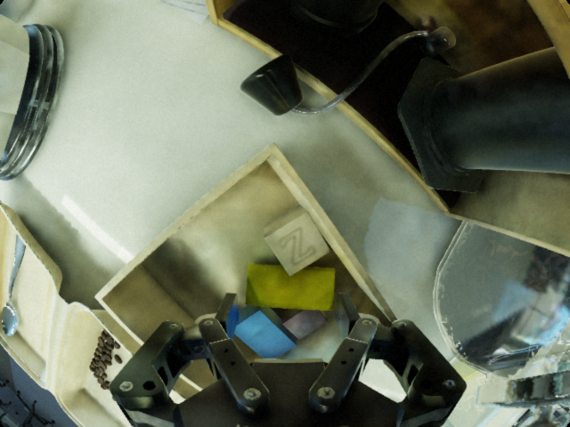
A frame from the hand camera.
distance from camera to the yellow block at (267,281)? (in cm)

15.9 cm

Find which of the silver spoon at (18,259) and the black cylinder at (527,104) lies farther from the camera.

the silver spoon

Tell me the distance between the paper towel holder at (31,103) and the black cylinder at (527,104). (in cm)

31.6 cm

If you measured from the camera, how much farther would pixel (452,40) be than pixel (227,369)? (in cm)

2.8 cm

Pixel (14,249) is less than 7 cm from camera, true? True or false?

false

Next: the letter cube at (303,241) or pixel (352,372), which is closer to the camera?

pixel (352,372)

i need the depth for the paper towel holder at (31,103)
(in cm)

10.5 cm

